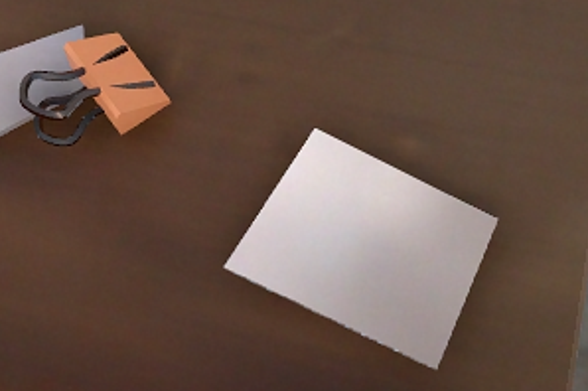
<question>Would you mind estimating how wide the light rectangular slab at (x=318, y=224) is? Report lengths in m.</question>
<answer>The breadth of the light rectangular slab at (x=318, y=224) is about 0.039 m.</answer>
<question>Let me know the depth of the orange binder clip. Report lengths in m.</question>
<answer>The photo places the orange binder clip at a depth of 0.171 m.</answer>
